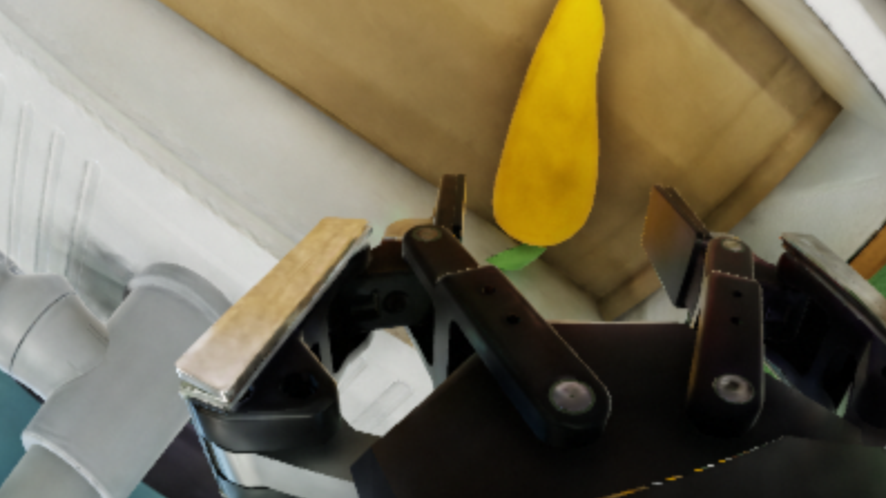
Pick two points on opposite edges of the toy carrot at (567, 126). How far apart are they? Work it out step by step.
True size ~ 3.2 cm
Endpoints: (513, 116), (598, 133)
Size in the image = sqrt((598 - 513)**2 + (133 - 116)**2) = 87 px
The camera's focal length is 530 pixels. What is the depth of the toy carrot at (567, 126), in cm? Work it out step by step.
Depth = focal length * true size / size in the image = 530 * 3.2 / 87 = 19.5 cm
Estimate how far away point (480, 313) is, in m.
0.09
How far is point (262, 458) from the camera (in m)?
0.07
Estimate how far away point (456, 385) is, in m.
0.08
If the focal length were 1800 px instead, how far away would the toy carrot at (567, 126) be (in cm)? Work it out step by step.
Depth = focal length * true size / size in the image = 1800 * 3.2 / 87 = 66.2 cm
